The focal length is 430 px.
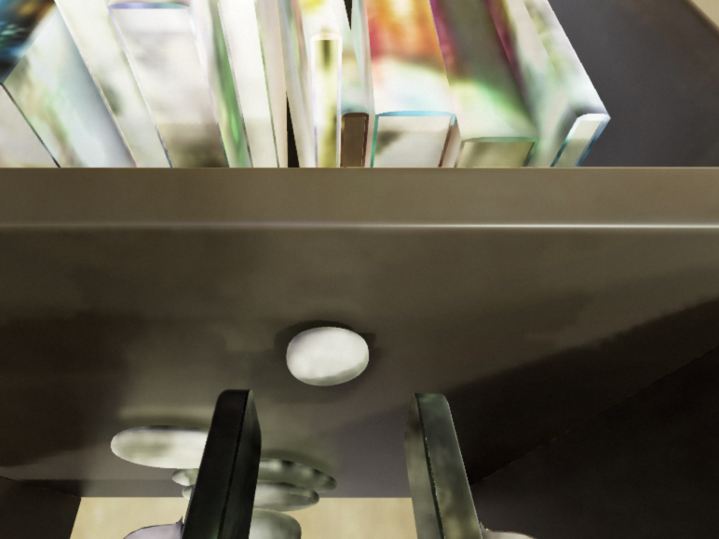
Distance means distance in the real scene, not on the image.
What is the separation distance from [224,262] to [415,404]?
0.049 m

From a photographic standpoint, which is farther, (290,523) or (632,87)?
(290,523)

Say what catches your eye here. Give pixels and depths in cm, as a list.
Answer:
- small white pebble (340, 351): 10.1 cm
- smooth oval pebble (189, 439): 17.3 cm

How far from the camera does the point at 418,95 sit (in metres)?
0.164

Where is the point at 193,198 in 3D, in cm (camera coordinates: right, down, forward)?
(-3.2, -1.3, 7.9)

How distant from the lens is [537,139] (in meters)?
0.159

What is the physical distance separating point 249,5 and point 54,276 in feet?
0.523

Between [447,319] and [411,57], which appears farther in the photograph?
[411,57]

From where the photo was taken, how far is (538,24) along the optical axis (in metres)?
0.166

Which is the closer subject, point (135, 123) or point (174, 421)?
point (174, 421)

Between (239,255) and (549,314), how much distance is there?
0.248 ft

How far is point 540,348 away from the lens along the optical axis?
0.127 m

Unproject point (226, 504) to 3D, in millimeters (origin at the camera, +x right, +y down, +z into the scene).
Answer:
(-22, 39, 71)

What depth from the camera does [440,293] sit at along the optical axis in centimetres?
9.9

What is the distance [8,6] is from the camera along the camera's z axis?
0.187 meters

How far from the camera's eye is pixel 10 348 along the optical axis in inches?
4.55

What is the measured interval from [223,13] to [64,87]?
0.279ft

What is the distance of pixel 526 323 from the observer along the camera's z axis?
0.113 m
